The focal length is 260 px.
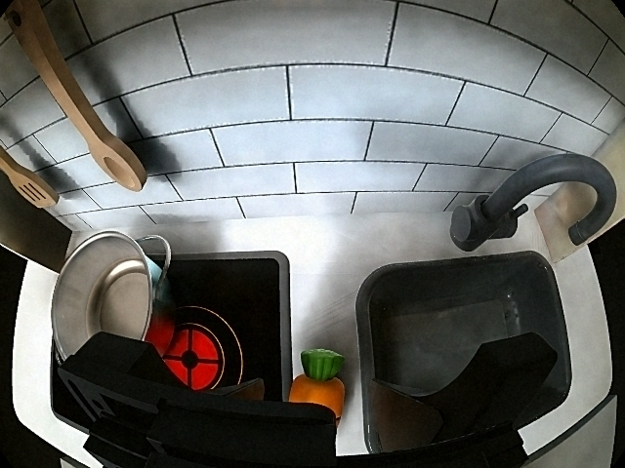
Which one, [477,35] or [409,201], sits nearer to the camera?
[477,35]

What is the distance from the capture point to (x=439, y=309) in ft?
0.845

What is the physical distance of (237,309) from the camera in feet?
0.653

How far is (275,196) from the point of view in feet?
0.692

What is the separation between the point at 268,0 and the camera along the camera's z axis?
0.077 m

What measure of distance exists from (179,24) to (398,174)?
17.4 centimetres

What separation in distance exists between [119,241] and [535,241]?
1.396 feet

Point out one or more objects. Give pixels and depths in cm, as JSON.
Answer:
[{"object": "wooden slotted spatula", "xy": [33, 190], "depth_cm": 12.6}, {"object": "wooden spoon", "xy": [71, 98], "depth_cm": 7.6}, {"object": "tap lever", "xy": [512, 232], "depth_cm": 19.7}, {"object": "silver pot", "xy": [107, 292], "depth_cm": 20.0}, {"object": "tap spout", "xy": [554, 171], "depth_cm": 11.9}]

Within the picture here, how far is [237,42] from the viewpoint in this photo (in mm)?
95

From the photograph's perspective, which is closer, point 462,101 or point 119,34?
point 119,34

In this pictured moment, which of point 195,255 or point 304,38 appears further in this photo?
point 195,255

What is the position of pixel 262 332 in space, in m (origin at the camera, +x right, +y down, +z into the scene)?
(-0.039, 0.077, 0.191)

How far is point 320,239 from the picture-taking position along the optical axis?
0.756ft

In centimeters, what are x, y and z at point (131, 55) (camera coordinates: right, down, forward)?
(-9.0, -8.9, 8.7)

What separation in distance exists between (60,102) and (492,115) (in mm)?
254

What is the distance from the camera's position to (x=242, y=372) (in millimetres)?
176

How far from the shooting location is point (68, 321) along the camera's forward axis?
0.503 feet

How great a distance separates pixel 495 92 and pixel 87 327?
378 mm
